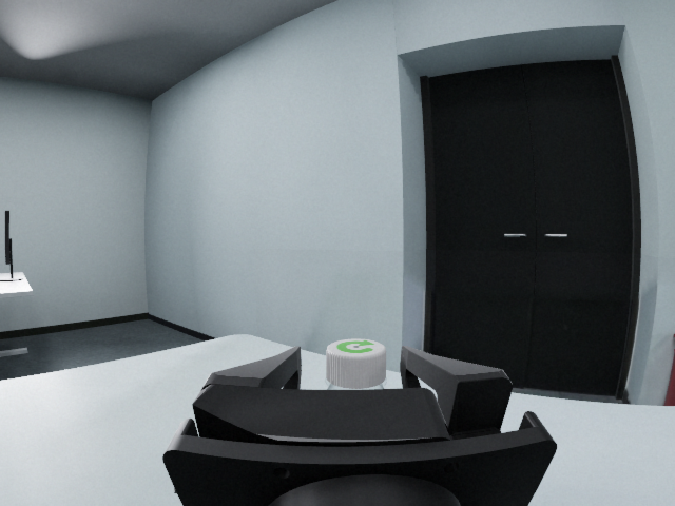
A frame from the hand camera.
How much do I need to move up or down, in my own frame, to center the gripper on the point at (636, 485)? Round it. 22cm down
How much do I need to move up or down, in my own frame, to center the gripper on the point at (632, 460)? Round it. 23cm down
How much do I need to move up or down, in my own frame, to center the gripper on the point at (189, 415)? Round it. 28cm down
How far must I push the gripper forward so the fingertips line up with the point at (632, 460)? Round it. Around 5cm
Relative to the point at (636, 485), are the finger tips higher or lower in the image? Higher
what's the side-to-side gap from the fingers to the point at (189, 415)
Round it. 25cm left
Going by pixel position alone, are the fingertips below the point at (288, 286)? Yes
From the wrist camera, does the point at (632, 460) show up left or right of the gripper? Right
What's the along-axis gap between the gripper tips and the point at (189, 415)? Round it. Around 25cm
